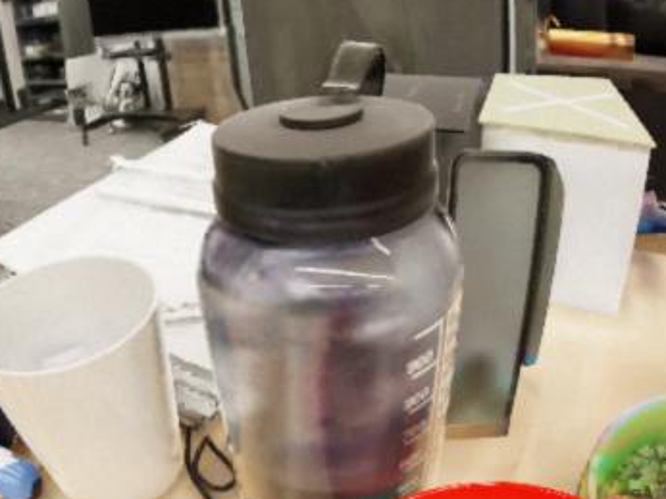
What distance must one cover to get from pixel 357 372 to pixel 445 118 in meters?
0.273

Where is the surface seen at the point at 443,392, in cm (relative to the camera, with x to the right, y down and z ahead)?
(3.9, 4.9, 18.7)

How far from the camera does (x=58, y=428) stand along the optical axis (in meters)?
0.216

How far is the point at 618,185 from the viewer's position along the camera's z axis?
0.353 metres

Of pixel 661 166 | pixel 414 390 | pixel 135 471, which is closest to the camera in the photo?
pixel 414 390

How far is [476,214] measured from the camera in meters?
0.269

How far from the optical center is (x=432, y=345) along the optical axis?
0.166 m

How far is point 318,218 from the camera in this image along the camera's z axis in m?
0.143

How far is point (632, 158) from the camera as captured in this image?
34.0cm

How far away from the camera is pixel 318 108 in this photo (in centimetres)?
16.4

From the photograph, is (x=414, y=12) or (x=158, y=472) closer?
(x=158, y=472)

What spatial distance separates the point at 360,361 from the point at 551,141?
274 millimetres

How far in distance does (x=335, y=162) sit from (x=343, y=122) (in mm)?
23

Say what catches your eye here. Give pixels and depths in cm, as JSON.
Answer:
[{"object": "cup", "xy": [64, 411], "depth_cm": 21.1}]

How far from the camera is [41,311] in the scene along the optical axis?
10.93 inches

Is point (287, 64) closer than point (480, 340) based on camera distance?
No

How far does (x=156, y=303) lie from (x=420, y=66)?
0.618m

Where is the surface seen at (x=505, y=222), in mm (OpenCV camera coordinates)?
(86, -13, 269)
